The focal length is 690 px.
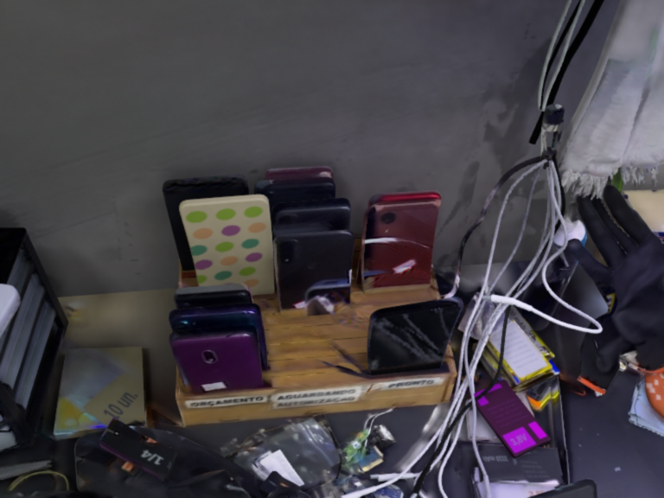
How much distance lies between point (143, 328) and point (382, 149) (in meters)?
0.349

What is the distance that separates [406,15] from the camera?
24.22 inches

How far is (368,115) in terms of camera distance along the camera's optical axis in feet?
2.269

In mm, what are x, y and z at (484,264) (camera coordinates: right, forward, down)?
(195, 887, 19)

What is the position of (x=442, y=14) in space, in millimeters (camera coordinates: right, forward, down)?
(98, 618, -209)

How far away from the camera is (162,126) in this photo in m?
0.674

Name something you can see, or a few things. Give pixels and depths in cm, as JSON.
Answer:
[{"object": "cream phone", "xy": [218, 230], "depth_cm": 67.8}, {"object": "black phone", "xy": [303, 273], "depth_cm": 69.3}, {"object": "dark red phone", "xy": [401, 260], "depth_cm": 73.2}, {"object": "black cable", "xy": [418, 490], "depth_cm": 67.4}, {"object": "white yellow-edged battery", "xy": [521, 347], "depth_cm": 76.2}]

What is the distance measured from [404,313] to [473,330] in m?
0.175

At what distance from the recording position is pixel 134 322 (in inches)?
32.26

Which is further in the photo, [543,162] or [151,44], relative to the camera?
[543,162]

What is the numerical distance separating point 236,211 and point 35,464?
0.328 metres

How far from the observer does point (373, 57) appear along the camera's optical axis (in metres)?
0.643

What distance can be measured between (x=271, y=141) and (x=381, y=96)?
0.391ft

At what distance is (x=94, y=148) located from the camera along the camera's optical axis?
0.684 meters

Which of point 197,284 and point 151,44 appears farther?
point 197,284

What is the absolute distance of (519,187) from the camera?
0.791m

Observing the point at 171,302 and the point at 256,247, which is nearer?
the point at 256,247

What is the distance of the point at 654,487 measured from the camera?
27.25 inches
